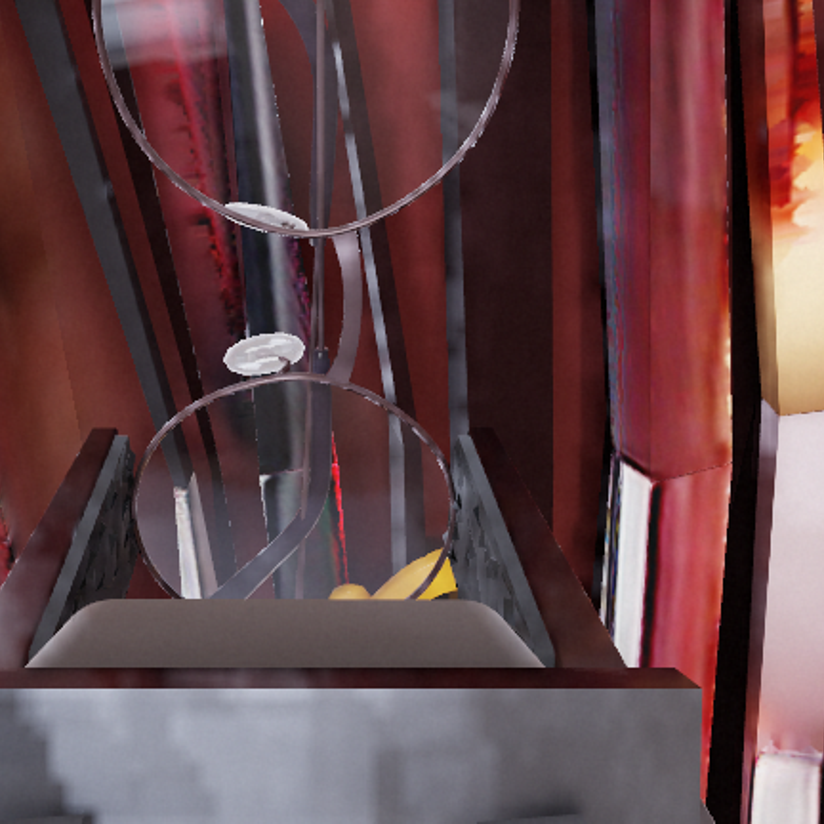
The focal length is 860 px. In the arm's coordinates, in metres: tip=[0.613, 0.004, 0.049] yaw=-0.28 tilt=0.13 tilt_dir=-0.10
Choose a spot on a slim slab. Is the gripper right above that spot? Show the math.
Slim slab: pixel (773, 134)
Going straight down, the gripper lands at: (265, 381)
Error right in the image ≈ 0.108 m
Error up in the image ≈ 0.050 m
Image right, in the arm's axes = (cos(yaw), sin(yaw)) = (cos(-0.28), sin(-0.28)) = (0.961, -0.276)
Image up, in the arm's axes = (-sin(yaw), cos(yaw)) = (0.276, 0.961)
Move = error right × image right + error up × image up = 0.108 × (0.961, -0.276) + 0.050 × (0.276, 0.961) = (0.118, 0.018) m
Goal = tip + move = (0.613, 0.004) + (0.118, 0.018) = (0.731, 0.022) m
Distance to move = √(0.118² + 0.018²) = 0.119 m
Lined up (within 0.02 m)? 0.119 ≥ 0.02, so no
